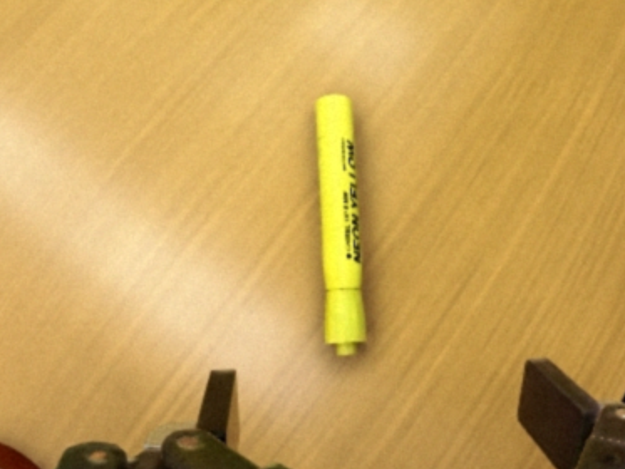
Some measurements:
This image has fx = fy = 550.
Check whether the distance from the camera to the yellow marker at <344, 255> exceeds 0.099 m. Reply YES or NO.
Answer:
YES
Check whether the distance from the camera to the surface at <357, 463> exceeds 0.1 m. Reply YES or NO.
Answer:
YES
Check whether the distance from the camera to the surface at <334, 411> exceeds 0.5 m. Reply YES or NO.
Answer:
NO
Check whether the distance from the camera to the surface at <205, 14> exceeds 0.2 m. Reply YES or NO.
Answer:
YES
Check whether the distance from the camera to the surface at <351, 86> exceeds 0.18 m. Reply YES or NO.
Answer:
YES
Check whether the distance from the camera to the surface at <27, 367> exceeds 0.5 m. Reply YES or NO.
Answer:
NO
